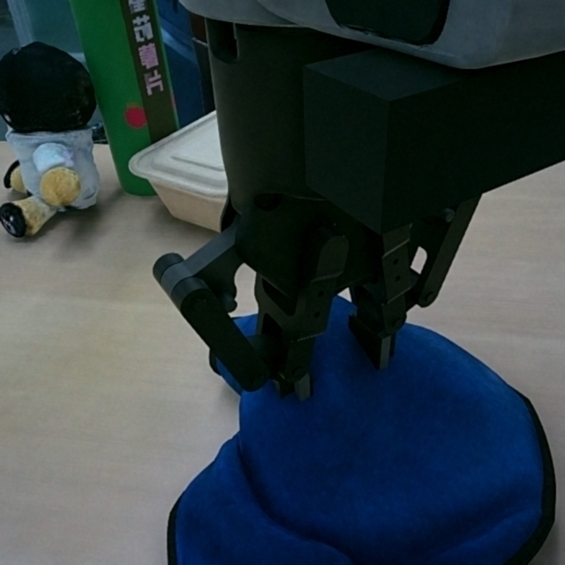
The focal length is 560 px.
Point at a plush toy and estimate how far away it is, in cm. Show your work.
Position in the image: (49, 86)
Edge pixels: (49, 45), (49, 218)
Size in the image = 218 − 45 = 173 px
Actual size ≈ 14.1 cm
Distance from the camera = focal length × actual size ÷ size in the image = 560 × 14.1 ÷ 173 = 45.6 cm
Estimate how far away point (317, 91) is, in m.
0.104
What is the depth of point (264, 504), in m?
0.233
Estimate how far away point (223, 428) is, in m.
0.319
